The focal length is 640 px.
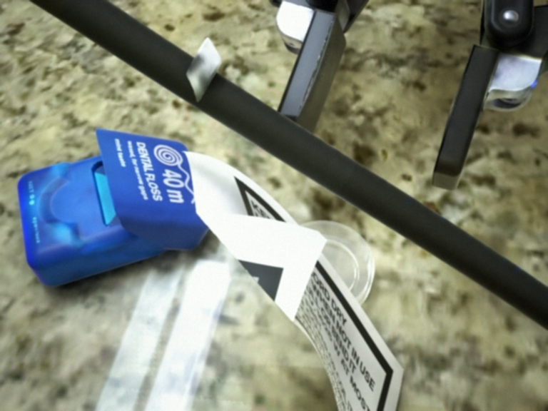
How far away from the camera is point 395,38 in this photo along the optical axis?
26.7 cm

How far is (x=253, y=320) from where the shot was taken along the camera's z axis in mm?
194

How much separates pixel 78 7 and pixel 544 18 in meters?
0.12

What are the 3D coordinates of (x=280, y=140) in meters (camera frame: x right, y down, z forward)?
(0.001, -0.013, 0.127)

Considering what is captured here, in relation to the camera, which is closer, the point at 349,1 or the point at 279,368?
the point at 279,368

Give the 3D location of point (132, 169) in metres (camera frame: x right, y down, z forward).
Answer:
(-0.044, -0.011, 0.200)

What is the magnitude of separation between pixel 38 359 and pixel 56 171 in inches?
2.37

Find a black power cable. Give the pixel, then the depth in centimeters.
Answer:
(286, 142), 12.8 centimeters

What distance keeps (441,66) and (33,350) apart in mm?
183

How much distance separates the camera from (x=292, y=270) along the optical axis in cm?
11.9

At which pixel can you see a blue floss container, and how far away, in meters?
(108, 205), 0.204 meters

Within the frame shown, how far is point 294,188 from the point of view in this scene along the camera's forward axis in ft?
0.73

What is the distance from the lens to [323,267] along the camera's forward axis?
161 millimetres

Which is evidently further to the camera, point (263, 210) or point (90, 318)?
point (90, 318)

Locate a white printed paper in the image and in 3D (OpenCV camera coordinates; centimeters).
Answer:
(338, 315), at (1.6, 2.8, 16.0)

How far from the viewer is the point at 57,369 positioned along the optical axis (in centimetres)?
18.8

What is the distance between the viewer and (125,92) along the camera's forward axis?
0.841 feet

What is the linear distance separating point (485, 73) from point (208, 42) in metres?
0.09

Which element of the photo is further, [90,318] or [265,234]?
[90,318]

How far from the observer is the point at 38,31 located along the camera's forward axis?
0.28m
